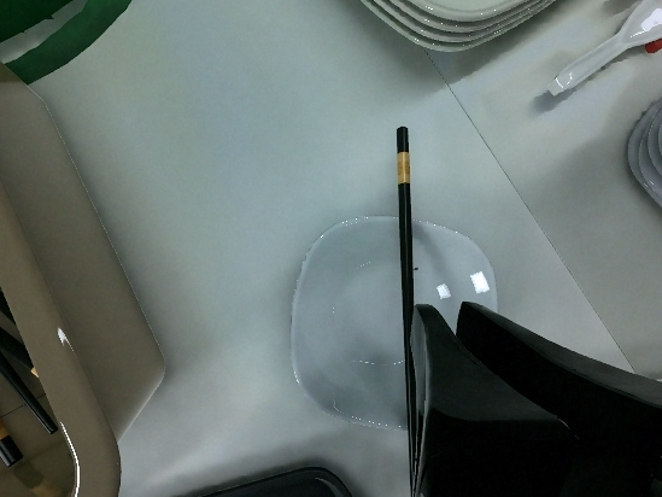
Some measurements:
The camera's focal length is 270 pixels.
direct distance the dish at (652,177)–the chopstick at (11,378):
45.5 centimeters
camera-to-chopstick at (11,378) distance:
17.7 centimeters
straight-line distance pixel (258,167) to pixel (252,177):
0.9 centimeters
measured distance pixel (109,398) to pixel (170,98):
20.1 centimeters
distance from camera to the dish at (652,177):
18.6 centimeters
Distance (pixel (504,296), pixel (409,203)):
10.6 centimeters
pixel (409,203) camera depth:
16.2 centimeters
estimated depth of pixel (109,398):
12.8 centimeters
